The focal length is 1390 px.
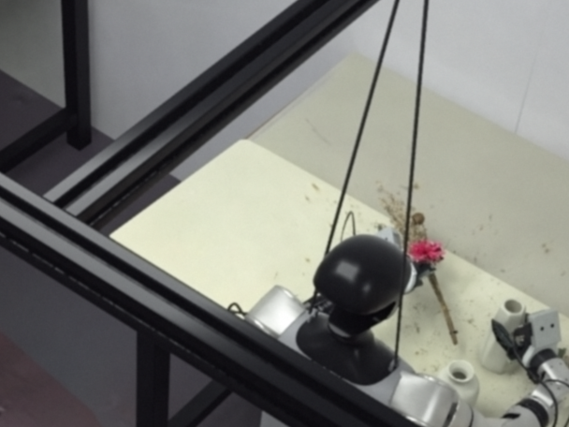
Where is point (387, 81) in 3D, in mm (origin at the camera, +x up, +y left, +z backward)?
(281, -221, -2973)

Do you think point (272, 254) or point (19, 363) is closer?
point (272, 254)

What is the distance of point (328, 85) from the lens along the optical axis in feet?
9.67

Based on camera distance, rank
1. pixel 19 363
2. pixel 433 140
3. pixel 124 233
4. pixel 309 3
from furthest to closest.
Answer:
1. pixel 19 363
2. pixel 433 140
3. pixel 124 233
4. pixel 309 3

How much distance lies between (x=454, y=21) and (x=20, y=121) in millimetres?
1525

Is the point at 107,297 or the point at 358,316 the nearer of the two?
the point at 107,297

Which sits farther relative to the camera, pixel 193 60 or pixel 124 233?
pixel 193 60

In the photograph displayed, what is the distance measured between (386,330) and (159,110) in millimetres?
1270

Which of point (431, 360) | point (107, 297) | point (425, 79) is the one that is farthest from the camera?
point (425, 79)

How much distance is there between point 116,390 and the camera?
10.880ft

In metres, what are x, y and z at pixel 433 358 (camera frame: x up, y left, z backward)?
(-0.255, -0.263, -2.438)

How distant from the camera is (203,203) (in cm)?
266.5

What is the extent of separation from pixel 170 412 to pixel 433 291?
0.97 metres

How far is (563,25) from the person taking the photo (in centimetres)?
273.4

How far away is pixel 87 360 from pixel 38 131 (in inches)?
27.39

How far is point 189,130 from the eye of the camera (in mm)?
1269

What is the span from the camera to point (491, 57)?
9.502ft

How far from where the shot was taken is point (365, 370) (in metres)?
1.98

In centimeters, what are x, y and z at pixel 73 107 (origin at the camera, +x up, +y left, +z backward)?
(28.6, 56.8, -378.7)

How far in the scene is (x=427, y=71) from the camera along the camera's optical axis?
3.04 m

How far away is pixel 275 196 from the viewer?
2696mm

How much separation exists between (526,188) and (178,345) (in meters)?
1.76

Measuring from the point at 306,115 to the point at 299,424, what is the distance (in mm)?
1837
